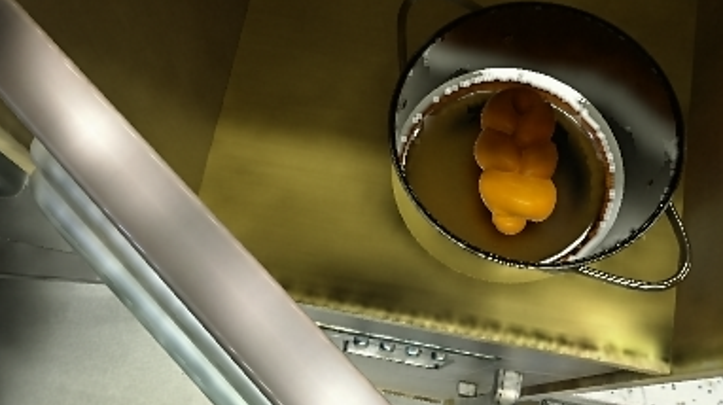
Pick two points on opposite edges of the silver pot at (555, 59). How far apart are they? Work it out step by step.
Physical size: about 13.2 cm
Opposite edges: (388, 130), (684, 147)
Size in pixels = sqrt((684 - 388)^2 + (147 - 130)^2) = 296 px
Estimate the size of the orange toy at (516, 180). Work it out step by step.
Physical size: about 7.7 cm
Opposite edges: (516, 87), (516, 232)
Size in pixels = 232 - 87 = 145 px
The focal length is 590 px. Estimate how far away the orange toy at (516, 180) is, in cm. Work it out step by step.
Depth = focal length * physical size / size in pixels = 590 * 7.7 / 145 = 31.3 cm
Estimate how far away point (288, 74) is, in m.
0.339
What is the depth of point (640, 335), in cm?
30.1
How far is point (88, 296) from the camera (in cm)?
108.3
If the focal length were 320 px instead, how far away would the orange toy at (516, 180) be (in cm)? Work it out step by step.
Depth = focal length * physical size / size in pixels = 320 * 7.7 / 145 = 17.0 cm
